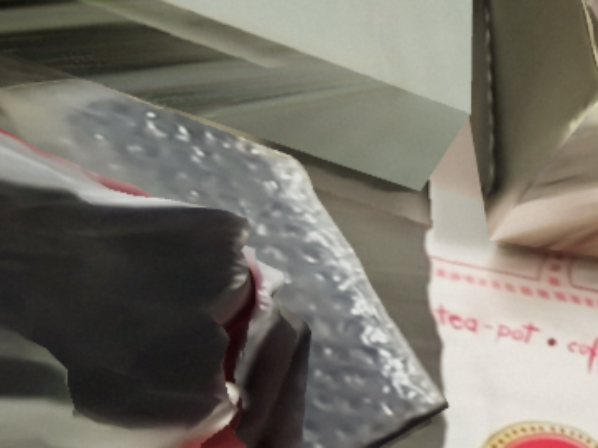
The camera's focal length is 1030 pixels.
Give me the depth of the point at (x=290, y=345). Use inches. It's roughly 13 in from the lens.
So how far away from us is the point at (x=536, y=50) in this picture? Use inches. About 17 in from the camera.
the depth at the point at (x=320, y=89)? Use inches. 16 in, roughly.
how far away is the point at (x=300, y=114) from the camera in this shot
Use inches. Its depth is about 16 in.
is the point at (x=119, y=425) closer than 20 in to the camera Yep
